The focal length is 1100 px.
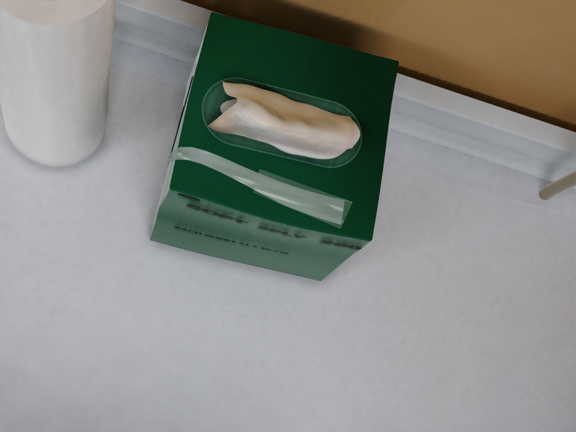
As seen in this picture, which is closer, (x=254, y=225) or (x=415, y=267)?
(x=254, y=225)

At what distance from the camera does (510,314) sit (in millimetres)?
737

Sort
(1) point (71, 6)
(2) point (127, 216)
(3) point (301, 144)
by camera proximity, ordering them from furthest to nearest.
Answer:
(2) point (127, 216)
(3) point (301, 144)
(1) point (71, 6)

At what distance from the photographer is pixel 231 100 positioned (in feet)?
1.986

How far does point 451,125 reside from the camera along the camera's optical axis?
73.7 centimetres

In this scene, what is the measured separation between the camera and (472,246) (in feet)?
2.441

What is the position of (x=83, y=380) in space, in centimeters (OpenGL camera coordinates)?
(-12.4, -10.0, -66.7)

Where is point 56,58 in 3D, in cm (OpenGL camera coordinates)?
(-11.2, 7.6, -52.9)

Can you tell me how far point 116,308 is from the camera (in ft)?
2.240

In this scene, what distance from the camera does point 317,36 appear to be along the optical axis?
0.714 meters

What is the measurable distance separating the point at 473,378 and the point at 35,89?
1.121ft

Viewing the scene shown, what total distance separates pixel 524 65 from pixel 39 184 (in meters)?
0.313

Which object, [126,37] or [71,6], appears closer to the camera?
[71,6]

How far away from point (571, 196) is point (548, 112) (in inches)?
2.79

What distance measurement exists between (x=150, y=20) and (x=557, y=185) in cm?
28.7

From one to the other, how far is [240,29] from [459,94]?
0.170 metres

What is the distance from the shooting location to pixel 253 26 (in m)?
0.620

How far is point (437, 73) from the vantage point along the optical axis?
2.367ft

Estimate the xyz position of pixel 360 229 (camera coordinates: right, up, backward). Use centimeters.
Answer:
(4.0, -0.7, -60.4)

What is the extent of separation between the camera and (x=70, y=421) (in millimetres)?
659

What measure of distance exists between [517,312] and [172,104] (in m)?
0.270

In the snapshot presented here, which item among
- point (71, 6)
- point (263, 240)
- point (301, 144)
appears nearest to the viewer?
point (71, 6)
